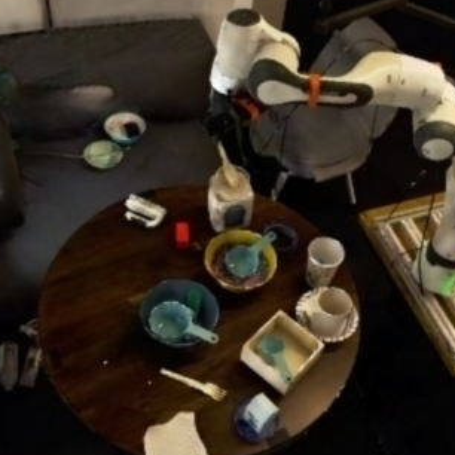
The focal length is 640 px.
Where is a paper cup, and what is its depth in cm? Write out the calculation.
Location: (326, 252)
Edge pixels: (308, 252), (343, 252)
Span in the image = 343 - 308 = 35 px
True span ~ 8.7 cm
Depth = focal length * true span / span in the image = 640 * 8.7 / 35 = 159.1 cm
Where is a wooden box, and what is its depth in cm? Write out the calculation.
Location: (308, 351)
Edge pixels: (261, 376), (301, 327)
Span in the image = sqrt((301 - 261)**2 + (376 - 327)**2) = 63 px
True span ~ 14.4 cm
Depth = focal length * true span / span in the image = 640 * 14.4 / 63 = 146.3 cm
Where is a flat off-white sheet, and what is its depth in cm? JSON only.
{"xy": [176, 437], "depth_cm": 132.9}
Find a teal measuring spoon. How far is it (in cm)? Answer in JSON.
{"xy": [272, 347], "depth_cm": 148.7}
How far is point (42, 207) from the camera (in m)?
2.543
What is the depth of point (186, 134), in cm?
291.9
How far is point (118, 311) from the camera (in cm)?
149.9
